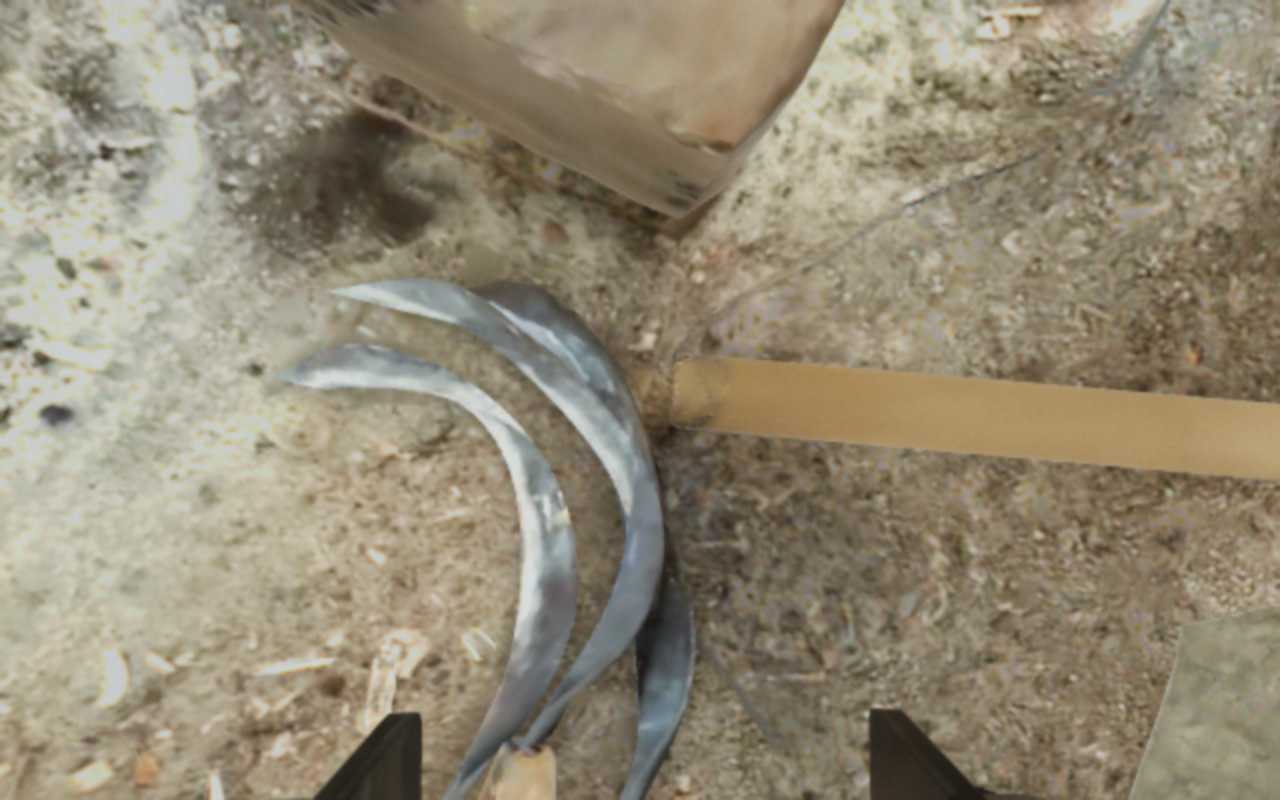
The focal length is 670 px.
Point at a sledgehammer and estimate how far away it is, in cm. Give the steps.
Location: (1043, 425)
Endpoints: (974, 453), (980, 378)
Apparent size = sqrt((980 - 974)^2 + (453 - 378)^2) = 75 px
Real size: about 3.9 cm
Depth = focal length * real size / apparent size = 670 * 3.9 / 75 = 34.8 cm
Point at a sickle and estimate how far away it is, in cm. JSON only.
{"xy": [535, 477], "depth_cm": 36.5}
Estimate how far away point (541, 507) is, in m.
0.366
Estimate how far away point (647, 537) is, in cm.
36.5
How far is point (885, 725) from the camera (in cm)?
12.0
